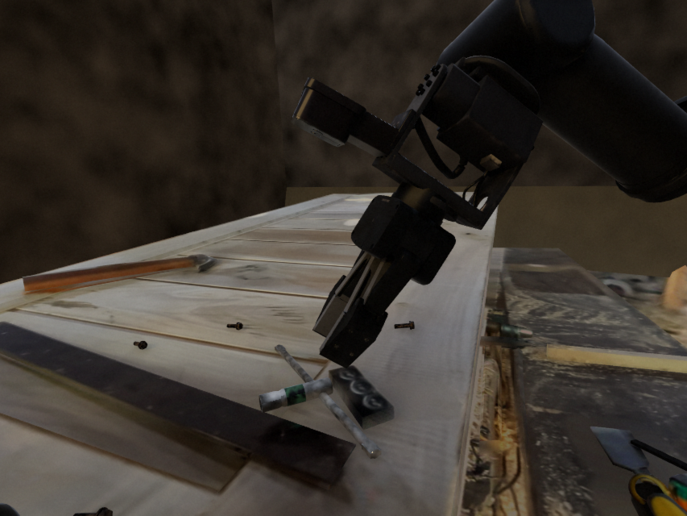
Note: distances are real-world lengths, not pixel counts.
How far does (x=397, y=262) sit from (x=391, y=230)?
2.4 centimetres

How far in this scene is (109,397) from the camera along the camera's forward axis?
1.213 feet

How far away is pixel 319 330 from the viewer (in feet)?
1.174

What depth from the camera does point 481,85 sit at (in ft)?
1.003

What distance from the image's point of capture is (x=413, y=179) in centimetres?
30.5

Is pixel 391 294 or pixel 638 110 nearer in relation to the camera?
pixel 391 294

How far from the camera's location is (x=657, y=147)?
1.169 ft

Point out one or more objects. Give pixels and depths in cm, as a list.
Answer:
- dark rectangular block (360, 387): 35.3 cm
- wooden strip (607, 358): 76.7 cm

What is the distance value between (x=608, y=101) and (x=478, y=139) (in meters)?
0.125

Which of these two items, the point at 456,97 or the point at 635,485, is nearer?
the point at 456,97

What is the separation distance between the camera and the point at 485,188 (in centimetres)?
34.5

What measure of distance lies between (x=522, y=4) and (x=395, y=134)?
0.431 feet

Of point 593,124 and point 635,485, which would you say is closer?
point 593,124

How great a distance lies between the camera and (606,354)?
76.6 cm

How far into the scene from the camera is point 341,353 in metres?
0.312

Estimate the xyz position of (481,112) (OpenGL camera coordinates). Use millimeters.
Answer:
(102, 108, -300)

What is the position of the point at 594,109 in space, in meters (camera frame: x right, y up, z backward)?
(0.210, 0.124, -0.341)

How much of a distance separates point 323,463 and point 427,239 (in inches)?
6.92
